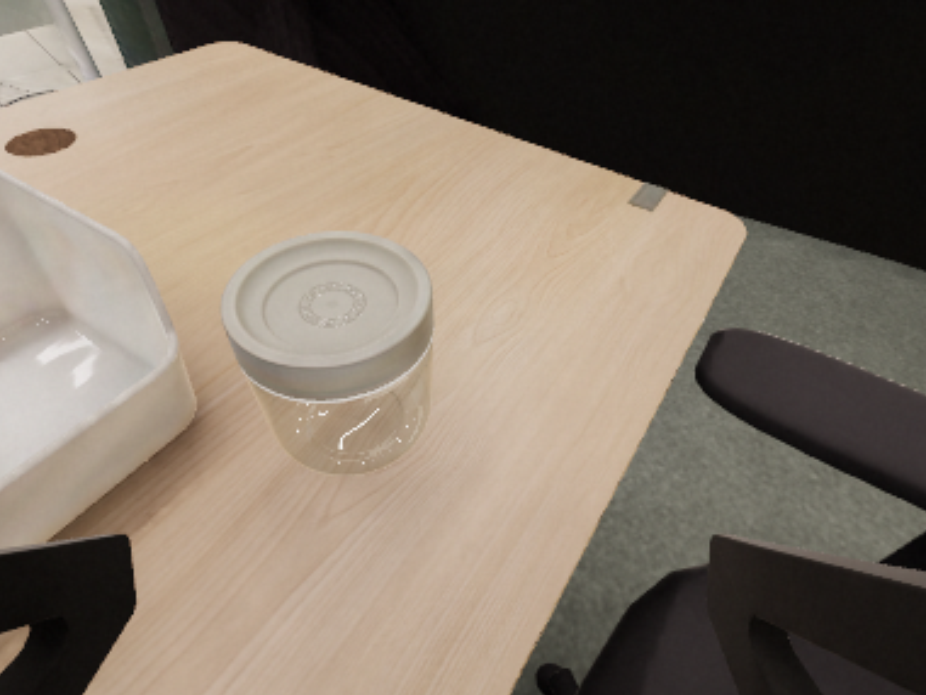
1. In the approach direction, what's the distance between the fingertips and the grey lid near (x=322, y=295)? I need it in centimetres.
About 13.0 cm
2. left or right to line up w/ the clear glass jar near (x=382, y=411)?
Left
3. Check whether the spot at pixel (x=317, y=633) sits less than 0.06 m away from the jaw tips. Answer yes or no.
No
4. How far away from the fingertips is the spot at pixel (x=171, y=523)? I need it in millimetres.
About 187 mm
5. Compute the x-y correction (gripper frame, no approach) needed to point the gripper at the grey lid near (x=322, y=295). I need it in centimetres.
Left 5.5 cm and up 4.1 cm
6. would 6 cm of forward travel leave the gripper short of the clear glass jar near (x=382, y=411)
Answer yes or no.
Yes
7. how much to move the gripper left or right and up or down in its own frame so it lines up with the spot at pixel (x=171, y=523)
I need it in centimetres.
Left 12.4 cm and down 5.6 cm
